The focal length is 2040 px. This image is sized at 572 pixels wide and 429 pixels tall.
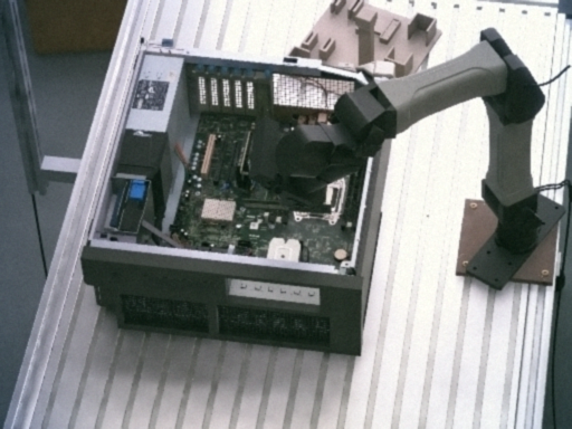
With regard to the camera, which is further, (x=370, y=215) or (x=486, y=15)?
(x=486, y=15)

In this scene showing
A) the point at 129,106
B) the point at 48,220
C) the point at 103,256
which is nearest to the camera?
the point at 103,256

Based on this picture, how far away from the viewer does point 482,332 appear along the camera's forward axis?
3158 mm

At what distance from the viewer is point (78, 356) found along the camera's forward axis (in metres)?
3.149

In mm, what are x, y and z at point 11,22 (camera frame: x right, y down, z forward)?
(-427, -298, 3169)

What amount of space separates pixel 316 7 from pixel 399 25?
0.517 ft

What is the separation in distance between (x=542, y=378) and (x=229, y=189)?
1.989 ft

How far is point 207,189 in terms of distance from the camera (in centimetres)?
332.6

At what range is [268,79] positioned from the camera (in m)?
3.322

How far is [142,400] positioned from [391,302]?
0.424 metres

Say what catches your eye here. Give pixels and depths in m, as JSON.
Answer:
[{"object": "green memory module", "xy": [250, 205], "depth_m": 3.041}]

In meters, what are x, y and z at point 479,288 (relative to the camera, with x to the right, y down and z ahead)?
(0.306, 0.117, 3.212)

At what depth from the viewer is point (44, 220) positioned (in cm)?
437.4

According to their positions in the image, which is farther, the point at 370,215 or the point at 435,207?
the point at 435,207

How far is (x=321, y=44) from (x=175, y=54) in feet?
1.112

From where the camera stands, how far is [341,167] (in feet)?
9.331

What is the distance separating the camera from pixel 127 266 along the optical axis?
304.4cm

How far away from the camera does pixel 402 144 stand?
11.183 feet
